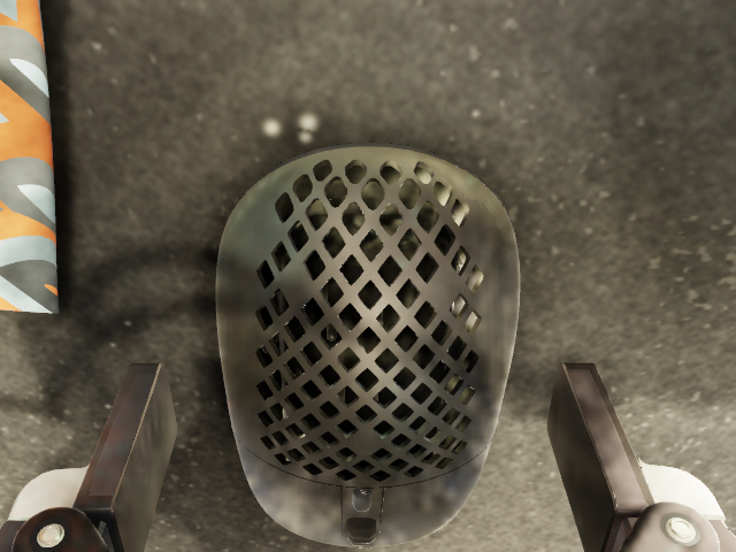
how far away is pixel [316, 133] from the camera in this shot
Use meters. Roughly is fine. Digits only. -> 0.14
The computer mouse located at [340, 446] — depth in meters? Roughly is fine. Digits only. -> 0.14
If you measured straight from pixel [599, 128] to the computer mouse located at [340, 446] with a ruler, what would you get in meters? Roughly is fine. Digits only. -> 0.08
